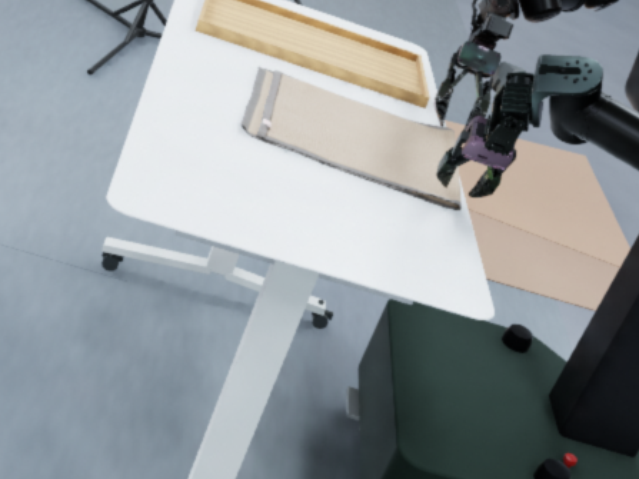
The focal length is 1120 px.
If I'm looking through this camera, how far away is the wooden tray at [383, 47]? No need to be exact.
2.5 metres
Check whether the brown towel at [282, 103] lies at a greater depth than the spot at [363, 403]. Return a boolean.
false
Estimate how far from the lens the spot at [332, 403] is. No need to be exact.
2.7 metres
Distance of the spot at [432, 122] from camera < 3.8 metres? Return a boolean.
true
Find the distance between the spot at [332, 403] and the spot at [618, 116]. No need to be exact.
1.3 metres
